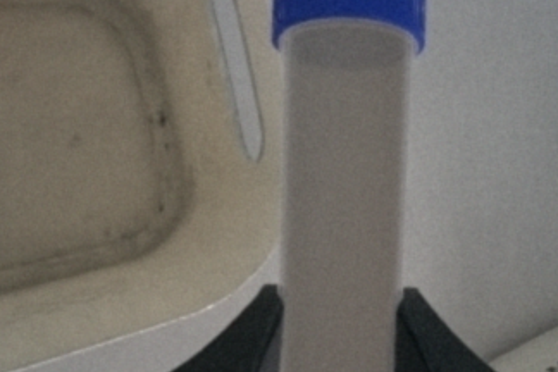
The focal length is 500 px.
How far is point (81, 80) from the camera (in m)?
0.275
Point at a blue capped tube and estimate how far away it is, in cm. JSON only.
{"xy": [348, 272], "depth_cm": 10.2}
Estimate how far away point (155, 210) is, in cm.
29.4
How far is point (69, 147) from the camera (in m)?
0.273
